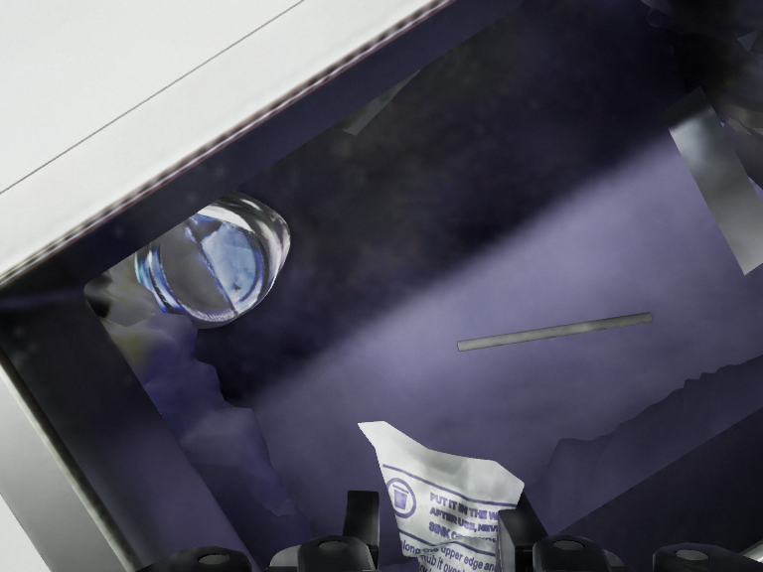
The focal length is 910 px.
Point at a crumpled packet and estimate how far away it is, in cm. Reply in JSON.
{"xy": [436, 506], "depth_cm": 18.3}
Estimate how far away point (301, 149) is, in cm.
57.9
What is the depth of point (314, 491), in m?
0.594
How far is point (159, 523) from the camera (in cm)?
24.5
